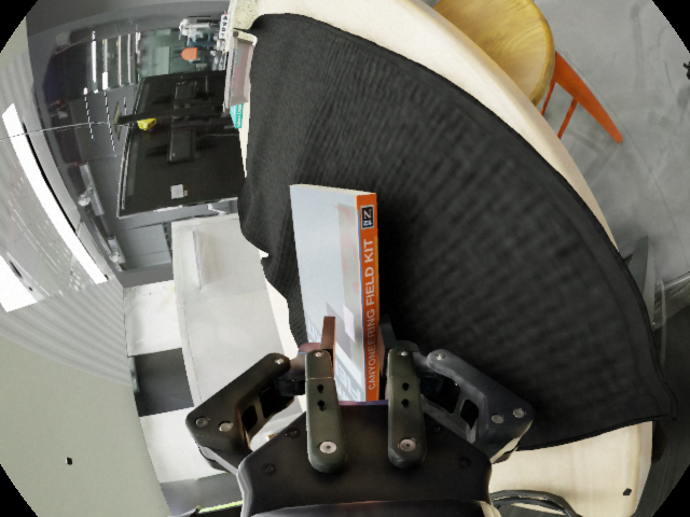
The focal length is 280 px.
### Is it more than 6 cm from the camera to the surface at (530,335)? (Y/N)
Y

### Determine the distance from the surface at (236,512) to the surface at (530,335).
Approximately 110.5 cm

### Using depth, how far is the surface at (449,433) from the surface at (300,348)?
Approximately 8.6 cm

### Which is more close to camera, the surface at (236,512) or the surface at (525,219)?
The surface at (525,219)

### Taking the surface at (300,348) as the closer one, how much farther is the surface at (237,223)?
Approximately 167.4 cm

